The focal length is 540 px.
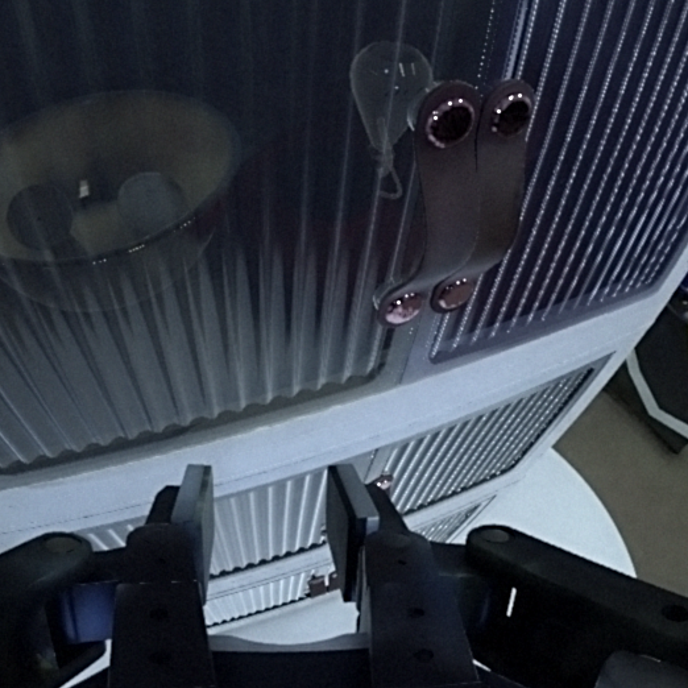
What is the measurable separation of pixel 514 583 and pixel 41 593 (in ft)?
0.25

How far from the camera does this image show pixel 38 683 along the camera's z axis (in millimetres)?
67

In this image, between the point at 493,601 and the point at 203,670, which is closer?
the point at 203,670

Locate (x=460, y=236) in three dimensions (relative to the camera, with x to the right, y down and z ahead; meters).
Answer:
(0.035, -0.031, 0.156)

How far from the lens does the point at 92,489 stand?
217 mm

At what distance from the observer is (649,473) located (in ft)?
5.57

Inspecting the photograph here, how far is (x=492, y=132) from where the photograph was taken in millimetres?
145

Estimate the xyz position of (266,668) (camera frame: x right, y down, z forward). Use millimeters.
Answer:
(-8, 41, 59)

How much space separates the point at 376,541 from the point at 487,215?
4.07 inches

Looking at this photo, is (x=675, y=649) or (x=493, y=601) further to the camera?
(x=493, y=601)

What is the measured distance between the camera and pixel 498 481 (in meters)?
0.53

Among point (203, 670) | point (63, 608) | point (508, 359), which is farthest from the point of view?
point (508, 359)

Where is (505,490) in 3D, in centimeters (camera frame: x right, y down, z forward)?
(18.4, 16.6, 57.9)

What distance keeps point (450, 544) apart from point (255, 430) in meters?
0.14

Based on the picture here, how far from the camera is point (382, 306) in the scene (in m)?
0.19

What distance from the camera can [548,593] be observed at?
3.05 inches

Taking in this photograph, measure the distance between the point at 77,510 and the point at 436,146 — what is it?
223 mm

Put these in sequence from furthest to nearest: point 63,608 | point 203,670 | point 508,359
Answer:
point 508,359
point 63,608
point 203,670

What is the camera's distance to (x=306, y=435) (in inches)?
9.86

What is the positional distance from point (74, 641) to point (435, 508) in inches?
17.77

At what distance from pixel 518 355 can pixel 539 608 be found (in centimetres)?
21.4

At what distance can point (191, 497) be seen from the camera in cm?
11.0

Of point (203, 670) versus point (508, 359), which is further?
point (508, 359)
